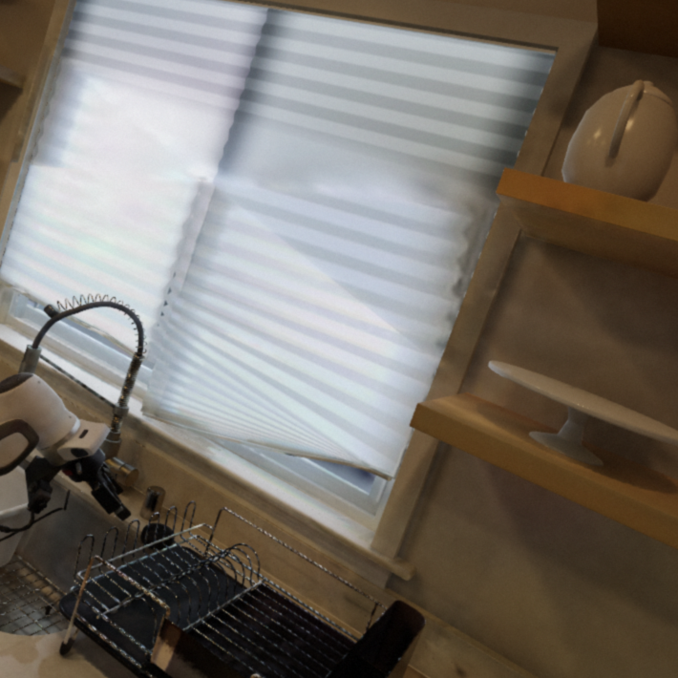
Q: How much distance separates the camera from the metal sink grid near (48, 605)? Spell it out.
A: one hundred twenty-eight centimetres
Q: How much distance separates the camera from the spot at pixel (83, 494)? Spell it out.
A: one hundred thirty-five centimetres
Q: How much distance separates the camera from the tap spout near (33, 357)? Spell it out.
A: one hundred twenty-seven centimetres
Q: How much distance separates the camera from the black container near (377, 675)? Spell it out.
A: eighty-three centimetres
